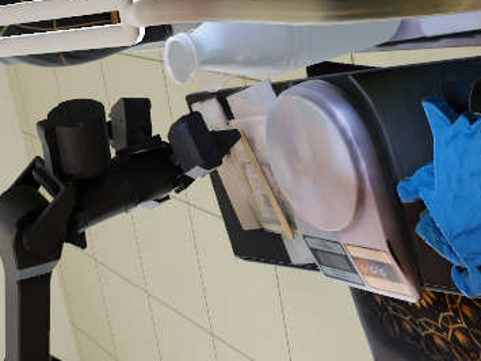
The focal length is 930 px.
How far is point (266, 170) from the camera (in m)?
1.062
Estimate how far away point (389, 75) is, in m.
0.861
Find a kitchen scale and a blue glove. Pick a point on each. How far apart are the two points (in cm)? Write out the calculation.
Kitchen scale: at (332, 171), depth ≈ 92.3 cm
Blue glove: at (476, 185), depth ≈ 79.1 cm
Gap across the image ≈ 11.3 cm
Depth gap = 92.3 − 79.1 = 13.2 cm
Total distance = √(gap across the image² + depth gap²) = √(11.3² + 13.2²) = 17.4 cm
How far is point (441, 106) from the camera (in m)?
0.791
